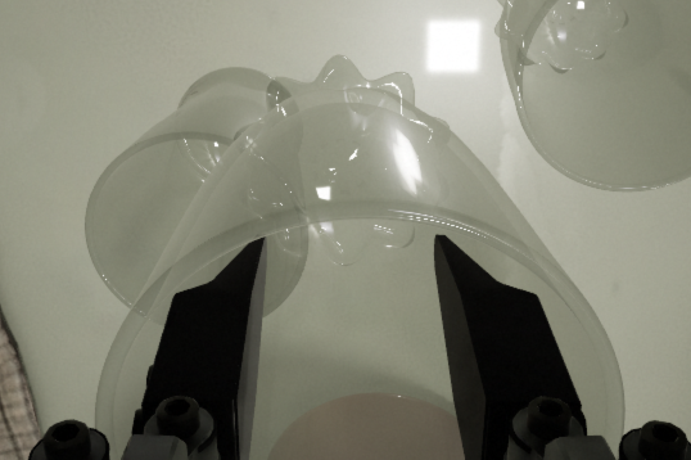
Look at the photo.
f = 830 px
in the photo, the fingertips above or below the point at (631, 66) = below
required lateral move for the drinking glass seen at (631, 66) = right
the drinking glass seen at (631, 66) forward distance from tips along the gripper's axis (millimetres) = 159
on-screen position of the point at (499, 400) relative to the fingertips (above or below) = below
